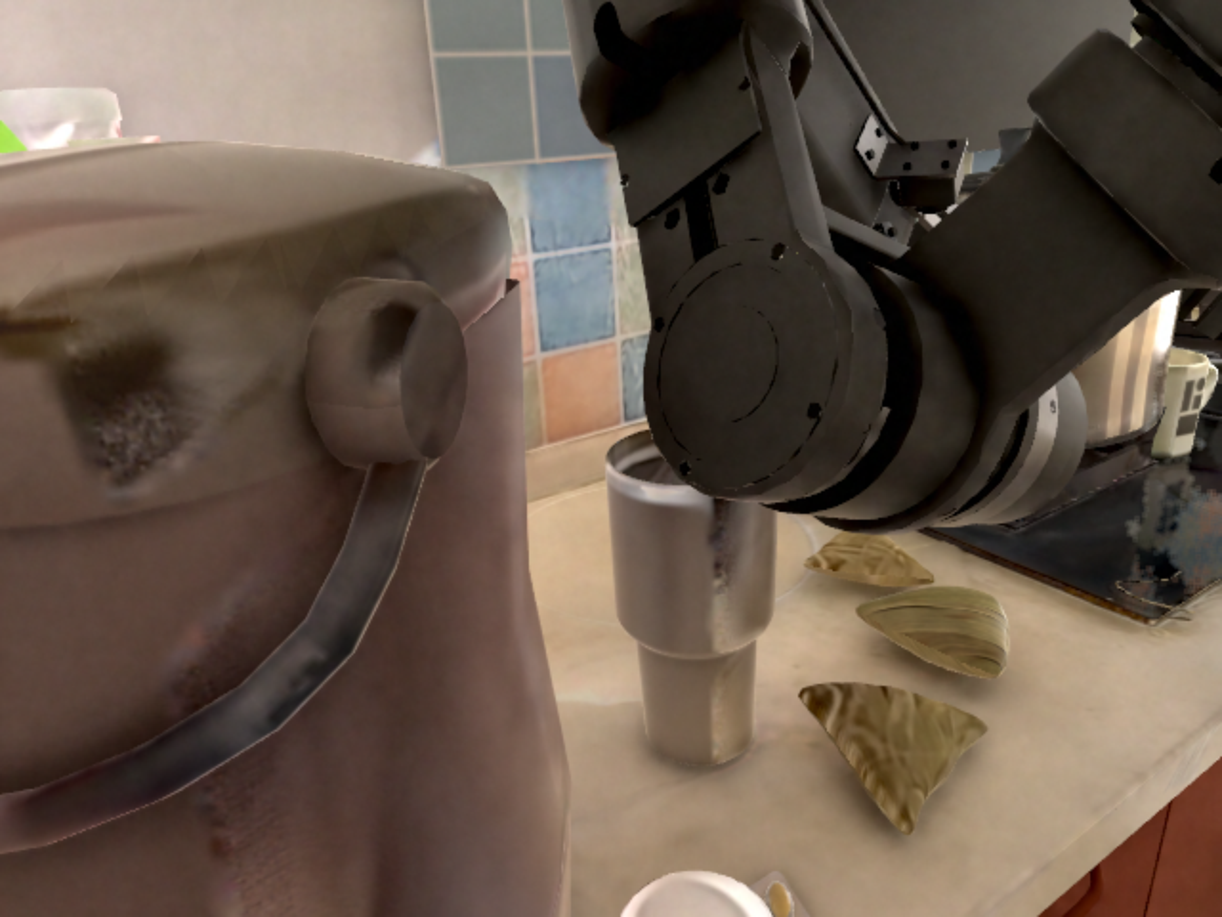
**Question:** Please tell me the depth of the green leaf parcel near 907,616 as seen from the camera.
(A) 40.2 inches
(B) 15.0 inches
(C) 24.5 inches
(D) 9.2 inches
**Answer:** C

**Question:** How long is the green leaf parcel near 907,616, measured along its longest visible side?
(A) 4.0 inches
(B) 2.0 inches
**Answer:** A

**Question:** distance camera the steel tumbler near 694,684
(A) 4.8 inches
(B) 20.4 inches
(C) 7.8 inches
(D) 12.6 inches
**Answer:** B

